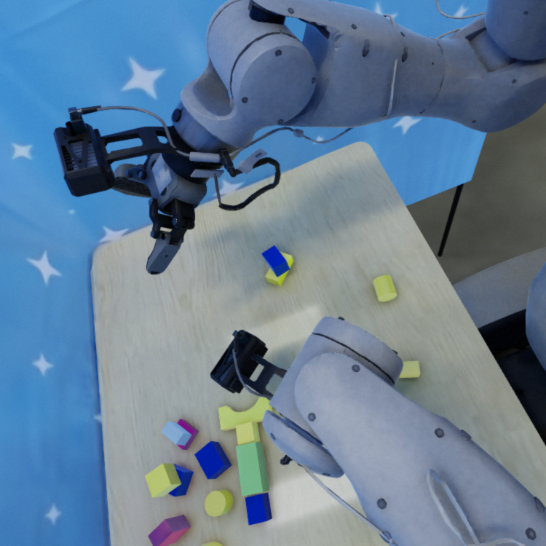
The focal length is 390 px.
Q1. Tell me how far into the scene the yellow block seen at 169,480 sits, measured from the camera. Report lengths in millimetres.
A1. 489

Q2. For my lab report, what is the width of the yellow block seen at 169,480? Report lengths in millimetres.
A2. 39

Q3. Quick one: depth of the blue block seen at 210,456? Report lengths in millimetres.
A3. 524

